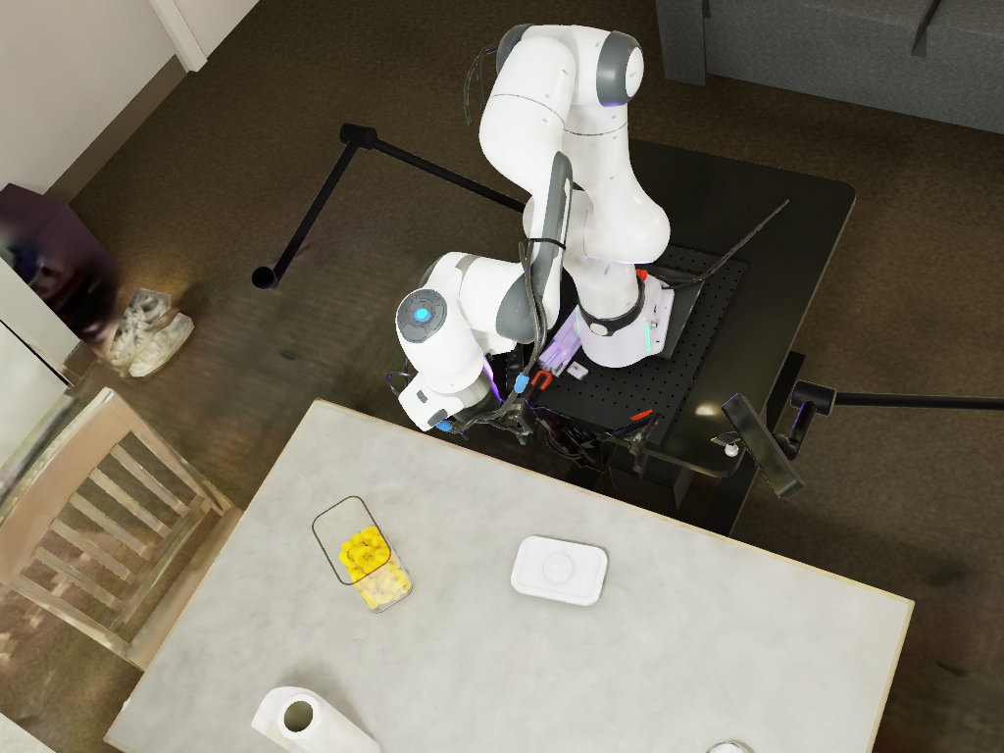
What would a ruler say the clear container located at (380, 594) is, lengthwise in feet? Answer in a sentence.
At full length, the clear container located at (380, 594) measures close to 0.7 feet.
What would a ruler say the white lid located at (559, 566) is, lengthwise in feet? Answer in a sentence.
At full length, the white lid located at (559, 566) measures close to 0.5 feet.
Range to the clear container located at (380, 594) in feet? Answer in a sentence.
In camera coordinates, the clear container located at (380, 594) has a depth of 5.9 feet.
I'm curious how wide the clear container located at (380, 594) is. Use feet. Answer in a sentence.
The width across the clear container located at (380, 594) works out to 0.3 feet.
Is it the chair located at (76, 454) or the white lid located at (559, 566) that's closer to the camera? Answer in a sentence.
Weighing the chair located at (76, 454) against the white lid located at (559, 566) for camera distance, the nearer is the white lid.
